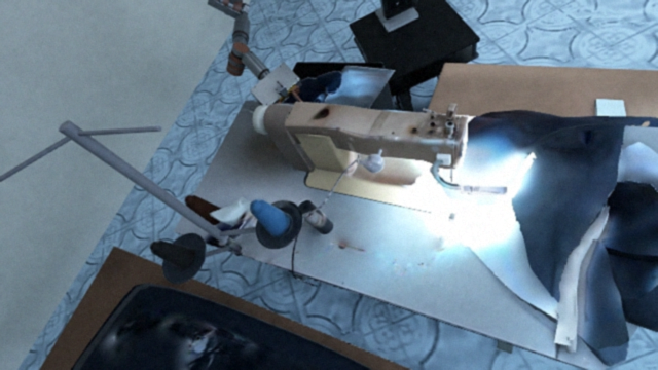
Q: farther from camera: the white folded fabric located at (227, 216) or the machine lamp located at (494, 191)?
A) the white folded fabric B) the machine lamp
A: A) the white folded fabric
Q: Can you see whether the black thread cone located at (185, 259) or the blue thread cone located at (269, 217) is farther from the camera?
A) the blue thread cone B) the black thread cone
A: B) the black thread cone
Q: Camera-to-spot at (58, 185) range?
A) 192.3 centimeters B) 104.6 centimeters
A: A) 192.3 centimeters
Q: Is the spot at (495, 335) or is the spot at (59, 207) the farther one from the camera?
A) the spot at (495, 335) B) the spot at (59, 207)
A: B) the spot at (59, 207)
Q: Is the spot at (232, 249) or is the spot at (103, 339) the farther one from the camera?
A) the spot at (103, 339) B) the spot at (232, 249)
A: A) the spot at (103, 339)
